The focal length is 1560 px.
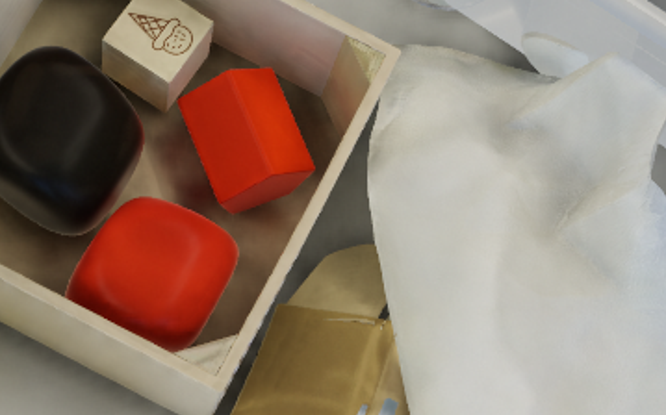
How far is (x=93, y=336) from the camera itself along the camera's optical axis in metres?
0.486

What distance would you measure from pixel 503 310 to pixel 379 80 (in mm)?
86

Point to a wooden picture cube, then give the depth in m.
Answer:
(167, 45), 0.538 m

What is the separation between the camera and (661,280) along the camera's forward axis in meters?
0.500

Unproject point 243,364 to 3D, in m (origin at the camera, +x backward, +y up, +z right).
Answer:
(-0.542, -0.055, -0.031)

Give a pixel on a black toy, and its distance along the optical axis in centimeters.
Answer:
(86, 130), 50.4 centimeters

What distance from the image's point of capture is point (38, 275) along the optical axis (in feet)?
1.762

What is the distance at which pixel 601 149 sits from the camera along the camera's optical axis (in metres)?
0.509

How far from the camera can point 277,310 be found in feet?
1.711

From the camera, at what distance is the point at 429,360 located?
49.1 centimetres

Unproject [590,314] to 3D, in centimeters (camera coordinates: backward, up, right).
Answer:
(-50.5, -3.4, 8.3)

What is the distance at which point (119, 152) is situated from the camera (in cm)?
51.2

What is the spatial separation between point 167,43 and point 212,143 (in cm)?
3.8

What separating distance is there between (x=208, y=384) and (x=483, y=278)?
0.093 m

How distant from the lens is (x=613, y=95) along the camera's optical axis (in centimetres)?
49.4

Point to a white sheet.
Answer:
(527, 228)

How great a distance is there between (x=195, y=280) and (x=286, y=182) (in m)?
0.061
